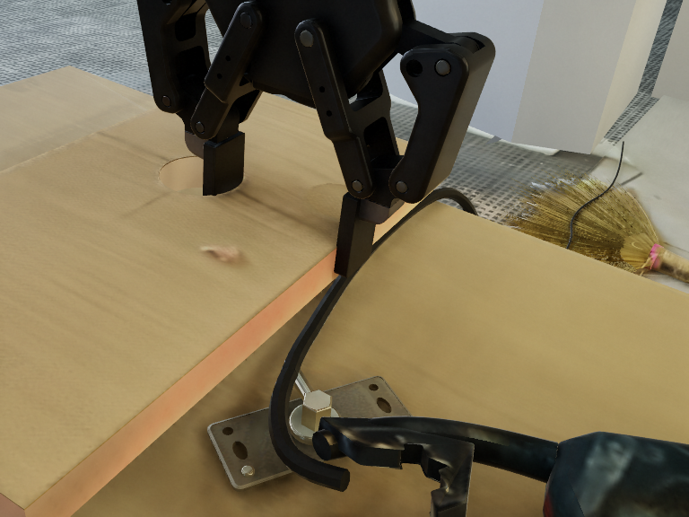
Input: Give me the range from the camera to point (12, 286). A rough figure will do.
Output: Around 0.26 metres.
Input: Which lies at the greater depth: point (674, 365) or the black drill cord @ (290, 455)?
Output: Point (674, 365).
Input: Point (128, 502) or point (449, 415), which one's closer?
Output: Point (128, 502) sits closer.
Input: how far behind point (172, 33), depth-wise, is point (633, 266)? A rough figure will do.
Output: 1.66 metres behind.
